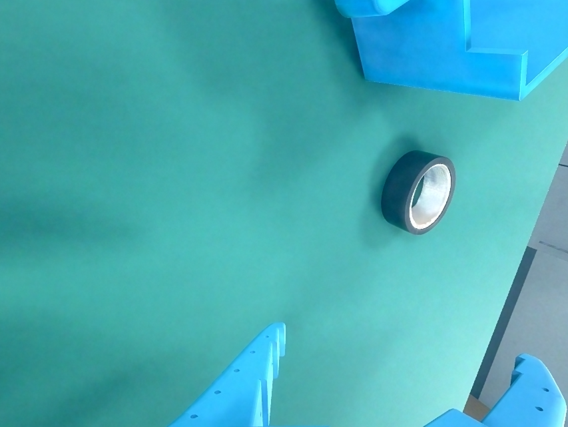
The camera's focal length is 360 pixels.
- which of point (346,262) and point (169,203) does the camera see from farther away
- Point (346,262)
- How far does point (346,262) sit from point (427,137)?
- About 10 centimeters
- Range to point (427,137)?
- About 23 centimeters
